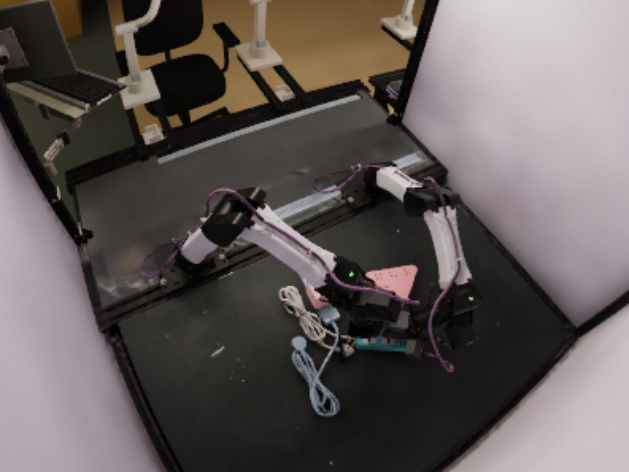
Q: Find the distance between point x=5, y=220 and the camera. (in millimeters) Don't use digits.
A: five hundred ninety-four millimetres
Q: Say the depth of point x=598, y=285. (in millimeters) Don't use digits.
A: nine hundred sixty-six millimetres
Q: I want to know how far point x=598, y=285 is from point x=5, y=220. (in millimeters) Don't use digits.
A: one thousand four hundred fifty-two millimetres
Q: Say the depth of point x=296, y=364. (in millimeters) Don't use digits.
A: nine hundred fifty-five millimetres
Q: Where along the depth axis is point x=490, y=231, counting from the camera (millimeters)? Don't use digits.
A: one thousand two hundred ninety-four millimetres
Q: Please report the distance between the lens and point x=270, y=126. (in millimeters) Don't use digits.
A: one thousand four hundred twenty-four millimetres
